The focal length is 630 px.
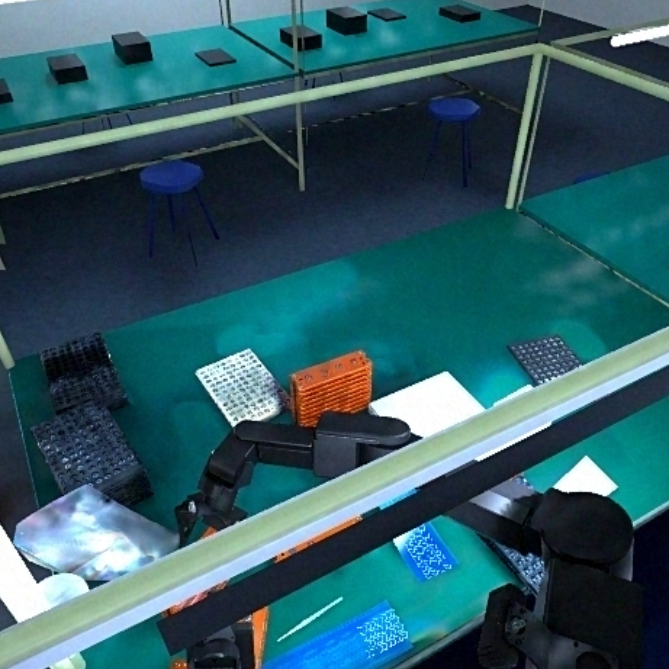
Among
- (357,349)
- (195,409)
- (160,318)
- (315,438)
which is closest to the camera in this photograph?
(315,438)

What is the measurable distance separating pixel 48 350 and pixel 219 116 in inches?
30.46

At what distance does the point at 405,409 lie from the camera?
61.42 inches

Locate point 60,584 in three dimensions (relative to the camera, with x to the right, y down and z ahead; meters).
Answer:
(-0.512, 0.466, 1.163)

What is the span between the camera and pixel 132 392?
1651 mm

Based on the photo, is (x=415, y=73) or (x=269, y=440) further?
(x=415, y=73)

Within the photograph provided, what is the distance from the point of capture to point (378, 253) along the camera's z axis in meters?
2.152

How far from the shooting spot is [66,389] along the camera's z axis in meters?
1.578

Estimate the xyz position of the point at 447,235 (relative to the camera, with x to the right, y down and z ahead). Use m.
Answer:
(0.402, -0.351, 2.234)

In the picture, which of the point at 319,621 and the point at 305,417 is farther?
the point at 305,417

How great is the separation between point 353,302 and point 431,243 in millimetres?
441

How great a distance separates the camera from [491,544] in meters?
1.289

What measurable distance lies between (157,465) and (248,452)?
0.439m

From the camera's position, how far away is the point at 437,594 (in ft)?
4.014

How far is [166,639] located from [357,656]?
1.834ft

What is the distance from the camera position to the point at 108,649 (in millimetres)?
1147

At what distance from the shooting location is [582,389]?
2.783 feet
